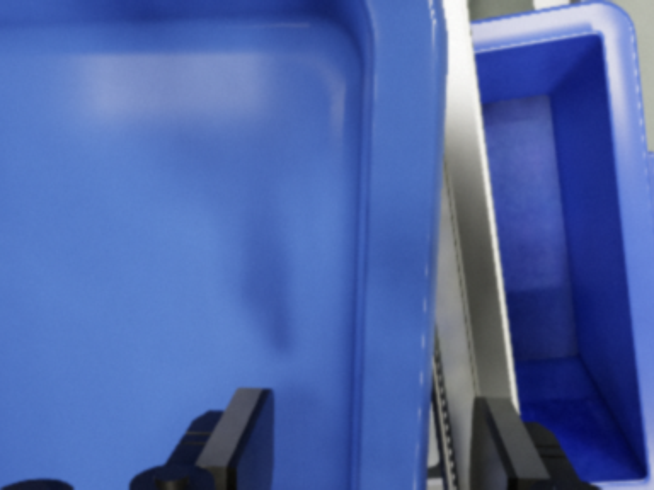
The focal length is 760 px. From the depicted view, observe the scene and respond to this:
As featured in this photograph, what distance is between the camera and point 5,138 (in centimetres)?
20.4

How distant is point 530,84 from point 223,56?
48.9 cm

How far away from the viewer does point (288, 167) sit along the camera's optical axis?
171mm

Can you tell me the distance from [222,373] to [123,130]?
2.52 inches

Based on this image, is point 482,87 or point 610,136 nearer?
point 610,136

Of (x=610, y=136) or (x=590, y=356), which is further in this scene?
(x=590, y=356)

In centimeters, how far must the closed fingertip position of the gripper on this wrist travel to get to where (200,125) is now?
8.3

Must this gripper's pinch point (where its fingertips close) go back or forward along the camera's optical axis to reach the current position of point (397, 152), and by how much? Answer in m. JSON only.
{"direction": "back", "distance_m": 0.019}

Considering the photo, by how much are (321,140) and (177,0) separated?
0.04 metres

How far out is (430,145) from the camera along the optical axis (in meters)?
0.13

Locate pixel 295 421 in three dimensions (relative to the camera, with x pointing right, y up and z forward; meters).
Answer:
(-0.007, -0.041, 0.180)

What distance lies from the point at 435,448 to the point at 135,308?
0.10m

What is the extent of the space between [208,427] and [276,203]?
0.179 ft

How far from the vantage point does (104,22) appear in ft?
0.60

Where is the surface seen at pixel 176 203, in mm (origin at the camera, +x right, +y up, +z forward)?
(-36, 10, 185)

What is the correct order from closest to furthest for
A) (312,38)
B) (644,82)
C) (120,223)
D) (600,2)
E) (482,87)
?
(312,38) < (120,223) < (600,2) < (482,87) < (644,82)

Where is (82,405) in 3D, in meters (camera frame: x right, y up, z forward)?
(-0.065, -0.043, 0.207)

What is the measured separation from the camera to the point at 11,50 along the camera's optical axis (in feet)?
0.65

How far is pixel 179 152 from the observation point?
182 millimetres

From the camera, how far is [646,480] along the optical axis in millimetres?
479

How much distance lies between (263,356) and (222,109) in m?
0.06

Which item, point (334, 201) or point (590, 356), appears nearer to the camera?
point (334, 201)

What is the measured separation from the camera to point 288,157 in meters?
0.17

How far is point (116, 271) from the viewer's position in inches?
7.69

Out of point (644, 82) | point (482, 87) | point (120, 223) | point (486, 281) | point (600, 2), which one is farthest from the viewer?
point (644, 82)

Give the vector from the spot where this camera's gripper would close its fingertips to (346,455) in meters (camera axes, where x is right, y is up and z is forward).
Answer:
(-0.004, -0.008, 0.025)

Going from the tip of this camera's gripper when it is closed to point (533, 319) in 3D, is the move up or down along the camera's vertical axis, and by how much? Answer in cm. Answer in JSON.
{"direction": "down", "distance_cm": 3.0}
